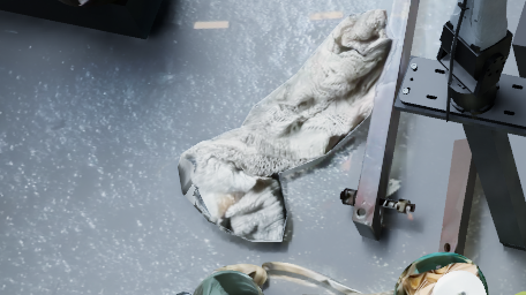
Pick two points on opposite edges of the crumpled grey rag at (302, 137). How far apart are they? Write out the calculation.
Real size ≈ 39.9 cm
Endpoints: (206, 218), (390, 65)
Size in the image = √((390 - 206)² + (218 - 65)²) = 239 px
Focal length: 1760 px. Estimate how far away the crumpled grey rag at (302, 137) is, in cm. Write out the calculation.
Depth = focal length × real size / size in the image = 1760 × 39.9 / 239 = 293.8 cm
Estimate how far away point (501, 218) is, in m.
2.739
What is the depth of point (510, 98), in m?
2.371
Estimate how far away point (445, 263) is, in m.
2.780
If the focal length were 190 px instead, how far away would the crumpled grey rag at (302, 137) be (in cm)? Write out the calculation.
Depth = focal length × real size / size in the image = 190 × 39.9 / 239 = 31.7 cm
